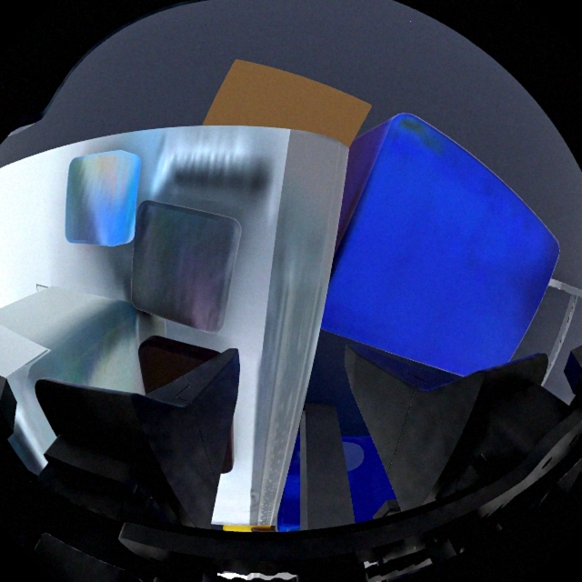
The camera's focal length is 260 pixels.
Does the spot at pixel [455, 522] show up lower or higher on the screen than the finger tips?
In the image, the spot at pixel [455, 522] appears lower than the finger tips.
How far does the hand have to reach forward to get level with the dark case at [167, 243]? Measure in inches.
I'd say 2.7 in.
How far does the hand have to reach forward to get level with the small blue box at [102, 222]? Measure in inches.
I'd say 2.3 in.
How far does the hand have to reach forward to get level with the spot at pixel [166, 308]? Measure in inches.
I'd say 2.8 in.
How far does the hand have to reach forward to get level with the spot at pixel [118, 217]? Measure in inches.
I'd say 2.3 in.
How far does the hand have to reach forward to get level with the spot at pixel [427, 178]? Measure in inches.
I'd say 11.1 in.
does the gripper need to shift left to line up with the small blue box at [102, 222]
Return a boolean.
True
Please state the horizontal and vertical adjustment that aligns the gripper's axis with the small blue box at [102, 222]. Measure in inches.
It's 5.0 in left and 2.7 in up.
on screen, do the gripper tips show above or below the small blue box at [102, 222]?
In the picture, the gripper tips are below the small blue box at [102, 222].
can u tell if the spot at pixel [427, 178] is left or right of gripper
Right, no doubt.
